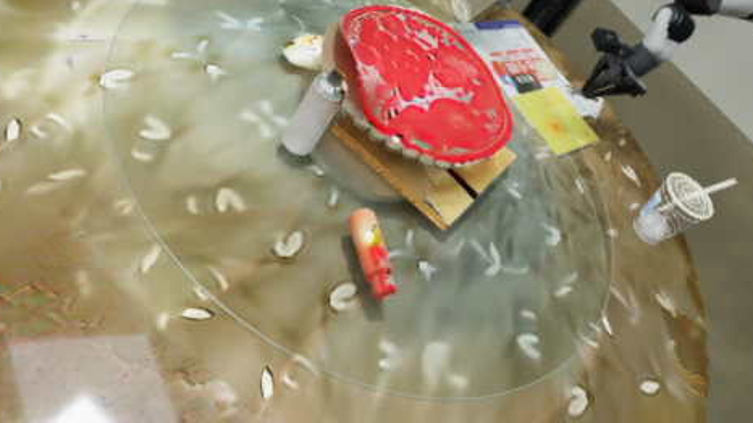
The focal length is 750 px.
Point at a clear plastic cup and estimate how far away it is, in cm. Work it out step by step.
Location: (652, 230)
Edge pixels: (647, 203), (678, 233)
Span in pixels = √((678 - 647)² + (233 - 203)²) = 43 px
Real span ≈ 7.3 cm
Distance = focal length × real span / span in pixels = 750 × 7.3 / 43 = 127.3 cm
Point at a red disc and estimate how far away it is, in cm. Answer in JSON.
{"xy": [419, 58], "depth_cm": 120.7}
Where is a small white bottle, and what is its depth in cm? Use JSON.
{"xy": [304, 120], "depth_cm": 103.6}
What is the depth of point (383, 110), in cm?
109.3
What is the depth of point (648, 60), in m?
1.314
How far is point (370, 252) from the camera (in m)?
0.982
